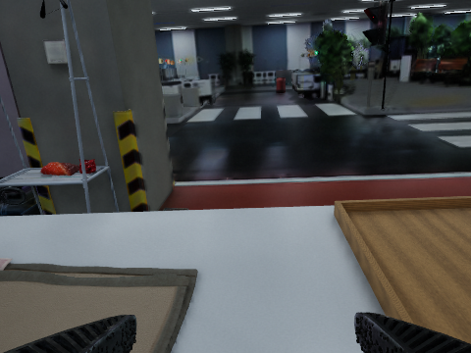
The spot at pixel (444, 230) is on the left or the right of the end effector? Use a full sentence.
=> The lateral correction needed for the spot at pixel (444, 230) is to the right.
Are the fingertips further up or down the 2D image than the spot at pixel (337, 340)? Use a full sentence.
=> In the 2D image, the fingertips appear further up.
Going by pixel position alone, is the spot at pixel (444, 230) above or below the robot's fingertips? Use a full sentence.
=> The spot at pixel (444, 230) appears above the robot's fingertips in the 2D image.
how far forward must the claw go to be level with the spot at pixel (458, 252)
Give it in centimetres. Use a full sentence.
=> The along-axis distance from the fingertips to the spot at pixel (458, 252) works out to 25.7cm.
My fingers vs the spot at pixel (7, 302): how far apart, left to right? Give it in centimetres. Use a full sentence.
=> Seen from the wrist camera, the spot at pixel (7, 302) is offset from the fingertips by 26.0cm left.
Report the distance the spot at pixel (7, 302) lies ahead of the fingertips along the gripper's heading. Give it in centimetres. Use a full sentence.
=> The remaining forward travel before the fingers are even with the spot at pixel (7, 302) is 20.5cm.
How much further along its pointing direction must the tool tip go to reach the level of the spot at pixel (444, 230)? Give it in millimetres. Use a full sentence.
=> The remaining forward travel before the fingers are even with the spot at pixel (444, 230) is 310mm.
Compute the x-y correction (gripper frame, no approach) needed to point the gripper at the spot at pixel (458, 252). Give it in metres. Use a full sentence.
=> To line the gripper up with the spot at pixel (458, 252) in its own frame, it should move 0.262m right and 0.068m down.
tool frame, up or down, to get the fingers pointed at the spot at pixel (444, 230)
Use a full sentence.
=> In the gripper frame, the vertical direction toward the spot at pixel (444, 230) is down.
